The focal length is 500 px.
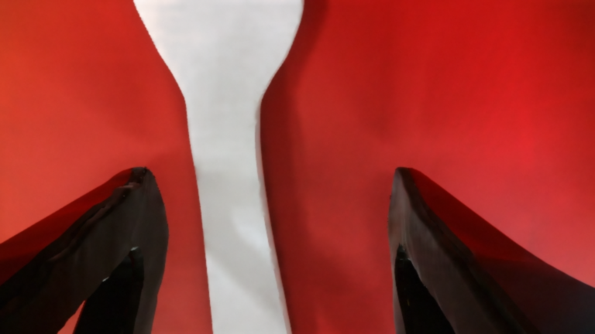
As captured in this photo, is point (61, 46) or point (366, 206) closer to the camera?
point (61, 46)

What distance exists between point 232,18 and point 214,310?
68 mm

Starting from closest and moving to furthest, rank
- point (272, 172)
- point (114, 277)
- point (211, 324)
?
1. point (114, 277)
2. point (272, 172)
3. point (211, 324)

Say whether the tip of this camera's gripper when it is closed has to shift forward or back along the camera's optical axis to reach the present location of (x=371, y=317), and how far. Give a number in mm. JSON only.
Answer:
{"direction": "forward", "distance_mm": 42}

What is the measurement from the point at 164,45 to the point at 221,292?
56 mm

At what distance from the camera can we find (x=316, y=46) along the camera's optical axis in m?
0.082

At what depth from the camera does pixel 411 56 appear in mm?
83

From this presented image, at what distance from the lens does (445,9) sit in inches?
3.08

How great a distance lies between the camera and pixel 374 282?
0.120 metres

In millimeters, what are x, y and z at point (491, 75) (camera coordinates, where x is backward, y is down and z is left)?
(-85, -16, -33)

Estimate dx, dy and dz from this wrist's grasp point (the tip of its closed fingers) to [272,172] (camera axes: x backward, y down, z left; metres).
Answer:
(-0.012, -0.005, 0.001)

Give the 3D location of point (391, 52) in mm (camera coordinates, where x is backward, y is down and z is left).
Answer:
(-82, -19, -15)

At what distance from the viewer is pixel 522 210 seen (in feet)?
0.346

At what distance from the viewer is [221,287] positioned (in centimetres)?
10.7

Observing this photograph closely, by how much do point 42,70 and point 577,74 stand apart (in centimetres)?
9.0

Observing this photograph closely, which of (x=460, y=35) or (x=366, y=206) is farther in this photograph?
(x=366, y=206)

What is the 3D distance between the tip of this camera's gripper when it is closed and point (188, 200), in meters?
0.025

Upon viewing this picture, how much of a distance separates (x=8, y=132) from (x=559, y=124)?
10.1cm

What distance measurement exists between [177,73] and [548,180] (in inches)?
2.93

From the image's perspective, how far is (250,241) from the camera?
0.316 feet

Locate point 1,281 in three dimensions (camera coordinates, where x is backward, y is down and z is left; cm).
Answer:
(-4.6, 1.0, 2.7)

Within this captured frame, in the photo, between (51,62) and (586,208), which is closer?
(51,62)

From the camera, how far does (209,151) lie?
83mm

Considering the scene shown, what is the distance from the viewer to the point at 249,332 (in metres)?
0.117

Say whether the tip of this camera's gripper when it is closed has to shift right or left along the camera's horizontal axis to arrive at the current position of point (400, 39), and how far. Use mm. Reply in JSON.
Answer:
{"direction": "right", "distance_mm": 21}

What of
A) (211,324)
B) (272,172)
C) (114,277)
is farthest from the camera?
(211,324)

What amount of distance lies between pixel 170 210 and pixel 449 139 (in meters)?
0.058
